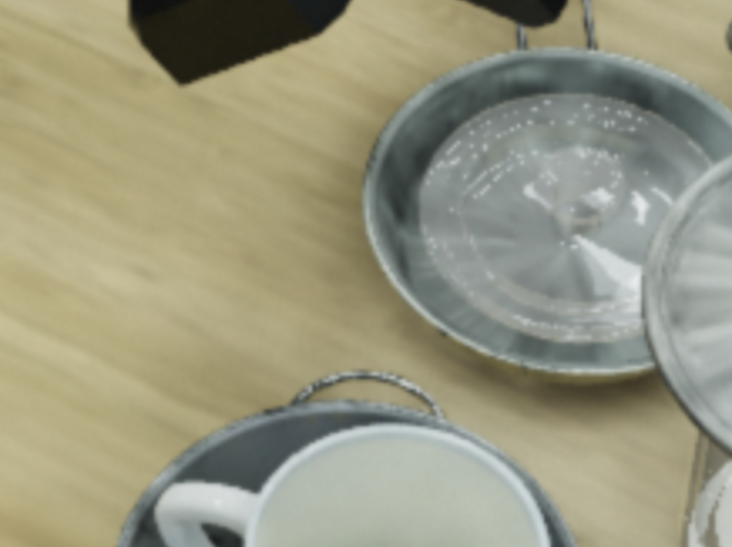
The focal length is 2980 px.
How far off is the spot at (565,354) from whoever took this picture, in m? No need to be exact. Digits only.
0.86
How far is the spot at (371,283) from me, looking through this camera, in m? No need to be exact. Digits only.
0.87
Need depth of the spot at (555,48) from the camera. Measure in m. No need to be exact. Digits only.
0.90
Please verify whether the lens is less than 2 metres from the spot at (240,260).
yes
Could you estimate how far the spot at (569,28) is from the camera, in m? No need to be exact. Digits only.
0.94
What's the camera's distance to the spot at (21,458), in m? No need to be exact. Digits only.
0.83
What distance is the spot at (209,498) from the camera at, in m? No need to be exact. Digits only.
0.73
